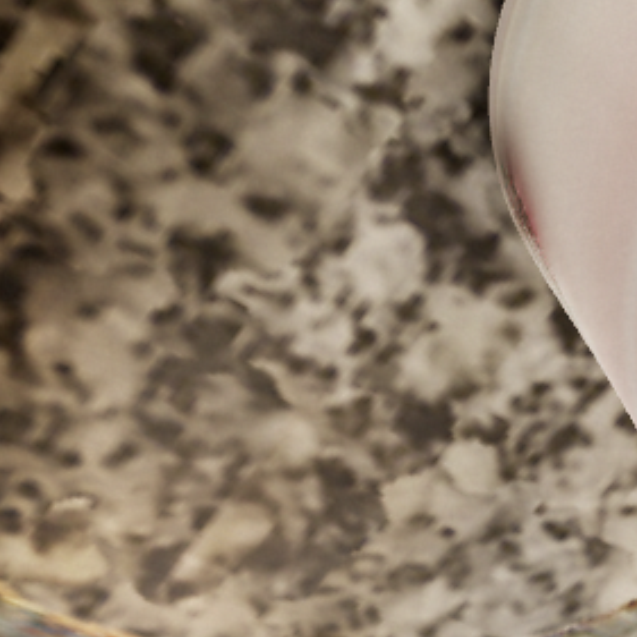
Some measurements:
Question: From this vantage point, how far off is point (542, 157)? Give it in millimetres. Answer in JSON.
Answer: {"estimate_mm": 165}

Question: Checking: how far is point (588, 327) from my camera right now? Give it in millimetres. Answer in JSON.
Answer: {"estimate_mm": 161}

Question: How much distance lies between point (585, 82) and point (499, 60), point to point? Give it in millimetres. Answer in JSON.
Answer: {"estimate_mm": 29}

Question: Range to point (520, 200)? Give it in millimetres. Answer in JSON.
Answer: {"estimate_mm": 179}

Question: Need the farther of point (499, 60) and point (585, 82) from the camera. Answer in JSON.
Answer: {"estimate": "point (499, 60)"}

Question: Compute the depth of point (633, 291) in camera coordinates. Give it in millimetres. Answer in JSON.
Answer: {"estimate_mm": 138}

